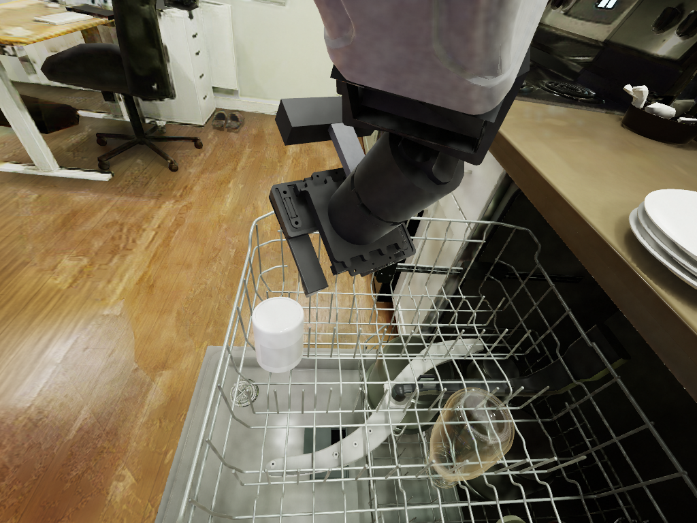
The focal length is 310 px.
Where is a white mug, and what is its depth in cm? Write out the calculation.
Pixel: (282, 329)
Edge pixels: (277, 296), (277, 373)
Span in the image = 373 - 296 = 77 px
Physical span ≈ 12.2 cm
Depth = focal length * physical span / span in the image = 310 * 12.2 / 77 = 49.1 cm
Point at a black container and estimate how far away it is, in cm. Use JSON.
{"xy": [650, 117], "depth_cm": 67.5}
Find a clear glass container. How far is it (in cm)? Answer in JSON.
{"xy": [469, 445], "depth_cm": 33.4}
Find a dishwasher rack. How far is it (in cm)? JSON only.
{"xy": [606, 351], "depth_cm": 45.0}
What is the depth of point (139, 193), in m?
1.755
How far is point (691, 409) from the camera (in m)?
0.720
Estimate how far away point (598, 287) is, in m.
0.815
